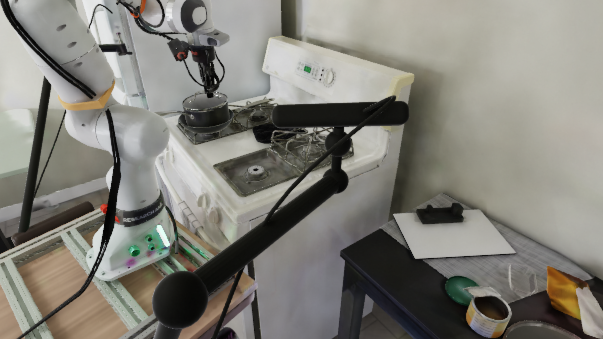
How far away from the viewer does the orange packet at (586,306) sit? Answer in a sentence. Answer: The camera sees the orange packet at (586,306) at a depth of 858mm.
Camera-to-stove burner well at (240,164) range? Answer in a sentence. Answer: From the lens, the stove burner well at (240,164) is about 1192mm away.
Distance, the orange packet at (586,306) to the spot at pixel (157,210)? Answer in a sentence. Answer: Going straight from the orange packet at (586,306) to the spot at pixel (157,210) covers 1053mm.
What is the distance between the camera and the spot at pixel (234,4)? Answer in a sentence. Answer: Seen from the camera, the spot at pixel (234,4) lies at a depth of 1444mm.
